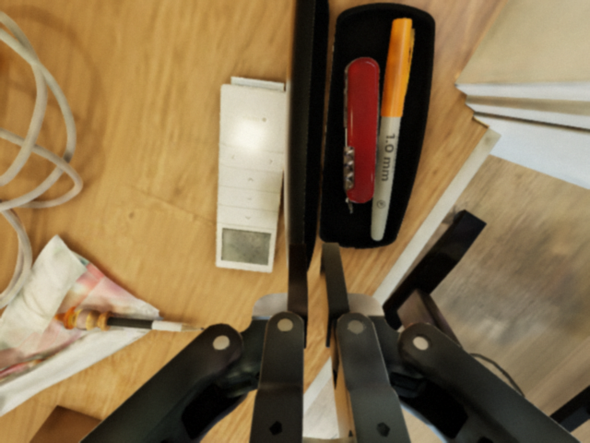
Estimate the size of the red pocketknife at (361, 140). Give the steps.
Real size ≈ 8.8 cm
Endpoints: (361, 57), (361, 202)
Size in the image = 202 - 57 = 145 px
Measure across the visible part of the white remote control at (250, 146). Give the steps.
Real size ≈ 13.2 cm
Endpoints: (247, 270), (253, 79)
Size in the image = √((253 - 247)² + (270 - 79)²) = 191 px
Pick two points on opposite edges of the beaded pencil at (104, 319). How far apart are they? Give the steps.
Real size ≈ 10.8 cm
Endpoints: (54, 317), (188, 324)
Size in the image = √((188 - 54)² + (324 - 317)²) = 134 px
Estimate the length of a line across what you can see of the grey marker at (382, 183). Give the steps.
Real size ≈ 8.5 cm
Endpoints: (375, 239), (391, 117)
Size in the image = √((391 - 375)² + (239 - 117)²) = 123 px
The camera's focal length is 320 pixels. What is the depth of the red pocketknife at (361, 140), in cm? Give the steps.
Distance = focal length · real size / size in the image = 320 · 8.8 / 145 = 19.4 cm
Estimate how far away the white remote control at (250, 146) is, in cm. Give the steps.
Distance = focal length · real size / size in the image = 320 · 13.2 / 191 = 22.1 cm
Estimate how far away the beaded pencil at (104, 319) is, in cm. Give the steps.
Distance = focal length · real size / size in the image = 320 · 10.8 / 134 = 25.8 cm
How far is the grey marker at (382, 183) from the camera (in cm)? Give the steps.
Distance = focal length · real size / size in the image = 320 · 8.5 / 123 = 22.1 cm
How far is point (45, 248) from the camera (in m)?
0.252
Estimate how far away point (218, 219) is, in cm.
23.0
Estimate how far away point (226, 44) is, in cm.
20.2
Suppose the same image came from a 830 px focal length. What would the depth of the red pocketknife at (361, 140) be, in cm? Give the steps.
Distance = focal length · real size / size in the image = 830 · 8.8 / 145 = 50.4 cm
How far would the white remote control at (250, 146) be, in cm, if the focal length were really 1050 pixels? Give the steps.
Distance = focal length · real size / size in the image = 1050 · 13.2 / 191 = 72.6 cm
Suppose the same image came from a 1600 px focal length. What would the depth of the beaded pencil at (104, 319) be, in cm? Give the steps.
Distance = focal length · real size / size in the image = 1600 · 10.8 / 134 = 129.0 cm
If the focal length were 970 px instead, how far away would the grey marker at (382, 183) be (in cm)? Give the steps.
Distance = focal length · real size / size in the image = 970 · 8.5 / 123 = 67.0 cm
